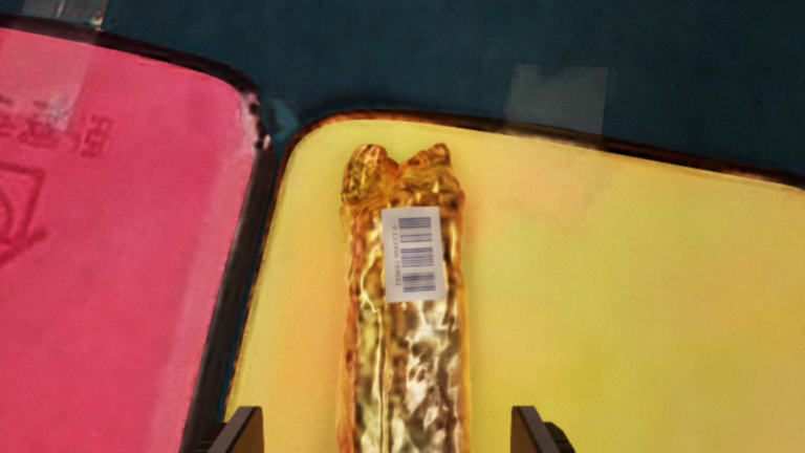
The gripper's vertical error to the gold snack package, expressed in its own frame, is 3.4 centimeters up.
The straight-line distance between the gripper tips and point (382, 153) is 12.7 centimeters.
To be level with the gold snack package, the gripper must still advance 3.1 centimeters.
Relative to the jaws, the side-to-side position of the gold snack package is 0.4 centimeters to the right.
